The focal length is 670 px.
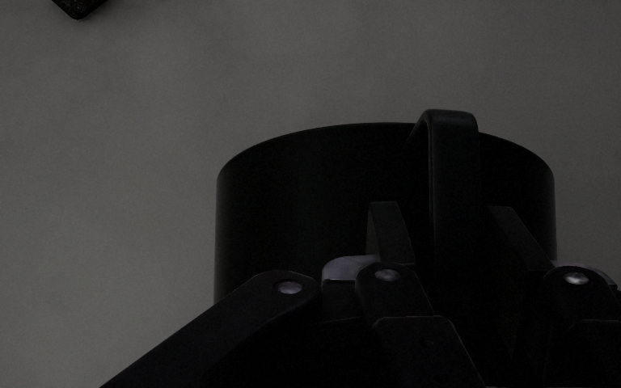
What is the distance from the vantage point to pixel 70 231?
0.32 meters

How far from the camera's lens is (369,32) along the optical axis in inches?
14.48

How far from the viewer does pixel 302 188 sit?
20.2 cm

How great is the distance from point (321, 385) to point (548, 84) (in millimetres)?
281

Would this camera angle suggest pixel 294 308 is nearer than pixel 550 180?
Yes

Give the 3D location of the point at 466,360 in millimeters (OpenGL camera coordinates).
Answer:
(22, -23, -93)

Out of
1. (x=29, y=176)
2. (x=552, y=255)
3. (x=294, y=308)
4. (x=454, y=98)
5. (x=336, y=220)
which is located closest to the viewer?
(x=294, y=308)

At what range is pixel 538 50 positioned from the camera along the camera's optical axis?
0.37 metres

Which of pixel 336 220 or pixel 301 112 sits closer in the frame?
pixel 336 220

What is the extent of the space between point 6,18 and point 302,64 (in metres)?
0.16

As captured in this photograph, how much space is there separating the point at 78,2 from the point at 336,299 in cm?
28.9

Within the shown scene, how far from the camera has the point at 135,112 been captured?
0.34m

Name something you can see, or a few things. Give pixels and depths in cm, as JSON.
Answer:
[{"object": "black wire mesh holder", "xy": [90, 9], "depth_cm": 36.5}]

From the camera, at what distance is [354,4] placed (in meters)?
0.38

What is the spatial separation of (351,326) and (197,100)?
247mm

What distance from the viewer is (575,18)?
0.38m

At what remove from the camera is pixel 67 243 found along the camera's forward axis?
1.035 feet

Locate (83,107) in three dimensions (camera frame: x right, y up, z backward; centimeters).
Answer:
(-11.6, 4.4, -34.5)
